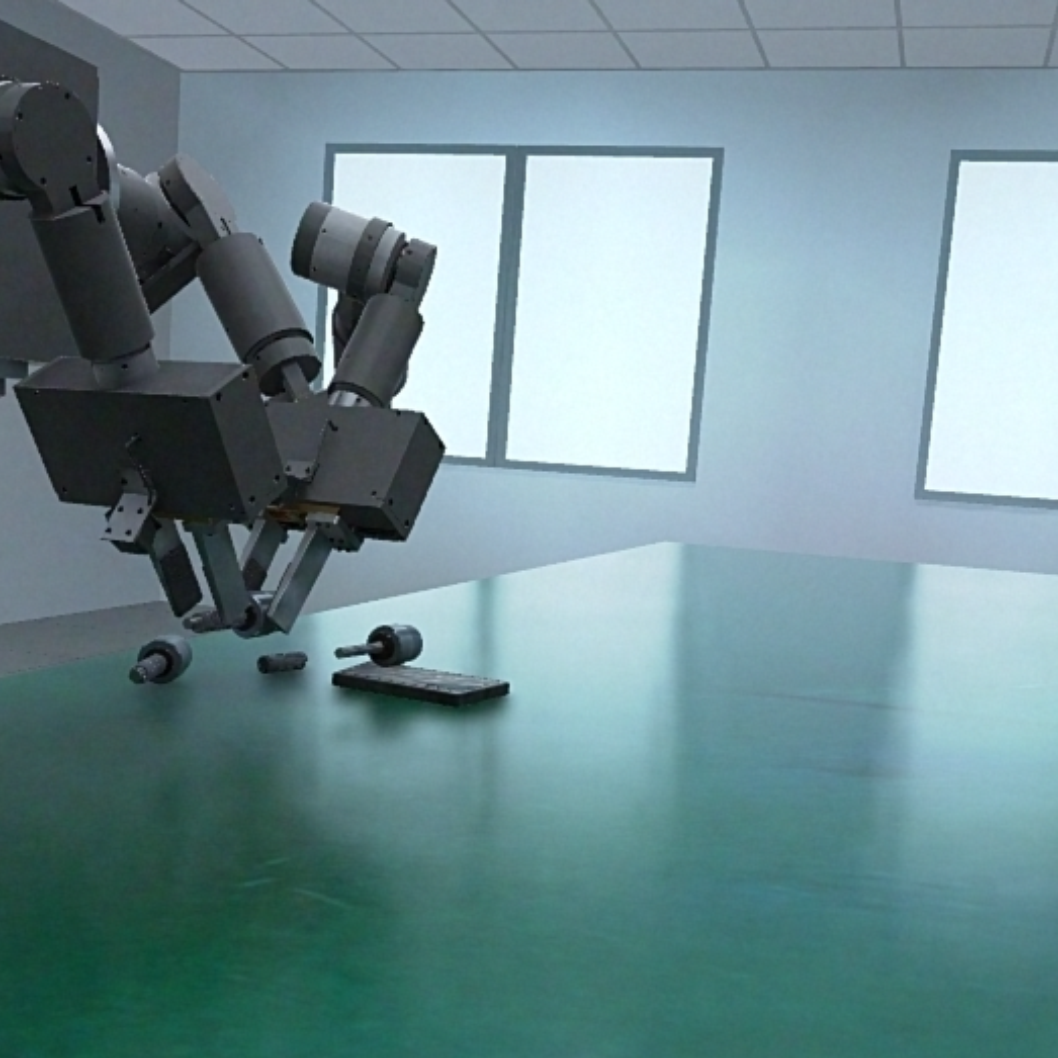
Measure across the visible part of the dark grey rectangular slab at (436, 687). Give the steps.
Physical size ≈ 11.9 cm
Edges: (337, 671), (499, 697)
Apparent size = √((499 − 337)² + (697 − 671)²) = 164 px
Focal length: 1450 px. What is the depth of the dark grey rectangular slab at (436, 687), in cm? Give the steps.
Depth = focal length × physical size / apparent size = 1450 × 11.9 / 164 = 105.2 cm
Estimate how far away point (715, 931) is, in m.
0.562
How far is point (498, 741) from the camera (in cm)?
90.2
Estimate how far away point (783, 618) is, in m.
1.799
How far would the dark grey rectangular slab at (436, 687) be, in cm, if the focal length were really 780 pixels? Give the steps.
Depth = focal length × physical size / apparent size = 780 × 11.9 / 164 = 56.6 cm
